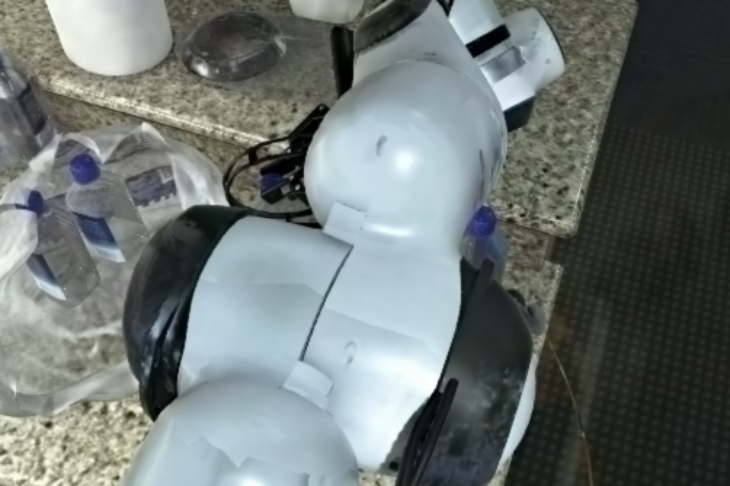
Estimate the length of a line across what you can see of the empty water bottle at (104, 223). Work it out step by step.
Physical size: about 7.1 cm
Edge pixels: (83, 234), (136, 207)
Apparent size = sqrt((136 - 83)^2 + (234 - 207)^2) = 59 px
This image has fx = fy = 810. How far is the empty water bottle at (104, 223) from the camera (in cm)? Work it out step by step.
Distance from the camera = focal length * physical size / apparent size = 810 * 7.1 / 59 = 97.5 cm
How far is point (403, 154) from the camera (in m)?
0.407
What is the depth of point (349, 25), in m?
1.207
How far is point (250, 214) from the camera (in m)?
0.439
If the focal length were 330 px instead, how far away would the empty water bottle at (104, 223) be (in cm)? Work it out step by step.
Distance from the camera = focal length * physical size / apparent size = 330 * 7.1 / 59 = 39.7 cm
